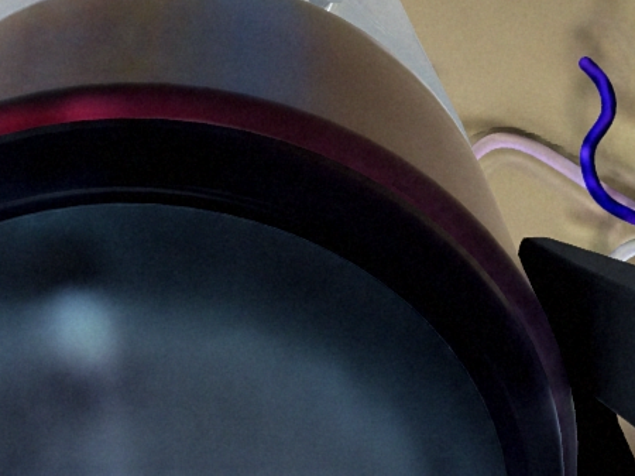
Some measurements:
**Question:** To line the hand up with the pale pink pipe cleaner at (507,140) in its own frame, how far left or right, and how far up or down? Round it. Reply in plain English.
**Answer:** Shift 5 inches to the right and 5 inches down.

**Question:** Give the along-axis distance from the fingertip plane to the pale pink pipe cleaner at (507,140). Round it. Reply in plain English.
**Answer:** About 14 inches, forward only.

